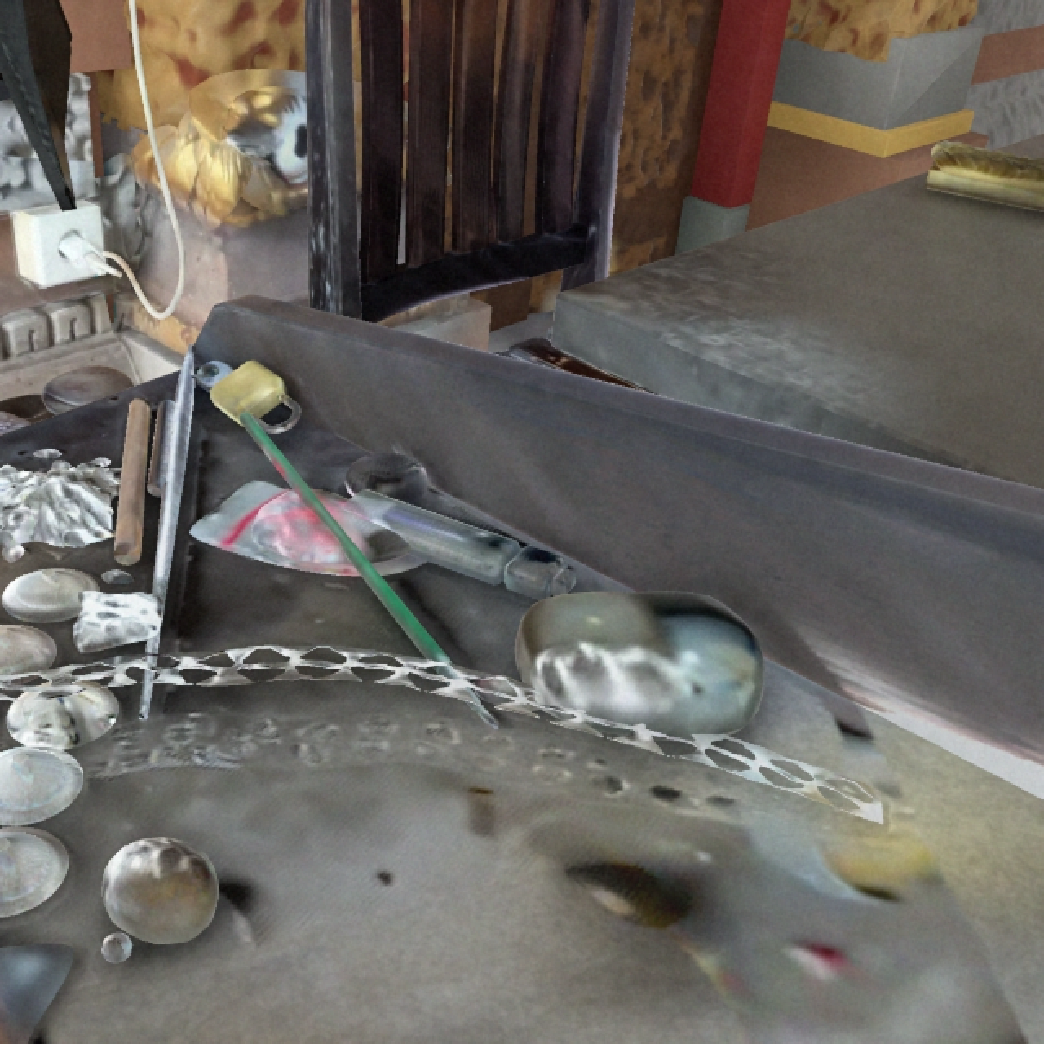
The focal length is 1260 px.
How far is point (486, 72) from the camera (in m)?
1.376
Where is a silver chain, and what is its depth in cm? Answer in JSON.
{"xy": [62, 685], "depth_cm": 33.9}
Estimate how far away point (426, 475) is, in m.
0.457
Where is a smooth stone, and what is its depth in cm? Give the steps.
Pixel: (674, 648)
Edge pixels: (517, 631), (765, 681)
Span in the image = √((765 − 517)² + (681 − 631)²) = 253 px
Physical span ≈ 7.2 cm
Depth = focal length × physical span ÷ span in the image = 1260 × 7.2 ÷ 253 = 35.9 cm
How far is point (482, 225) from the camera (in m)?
1.471
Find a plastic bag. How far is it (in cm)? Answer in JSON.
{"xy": [283, 530], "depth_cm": 41.9}
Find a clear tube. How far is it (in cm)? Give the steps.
Pixel: (473, 548)
Edge pixels: (342, 507), (572, 585)
Span in the image = √((572 − 342)² + (585 − 507)²) = 243 px
Physical span ≈ 8.4 cm
Depth = focal length × physical span ÷ span in the image = 1260 × 8.4 ÷ 243 = 43.6 cm
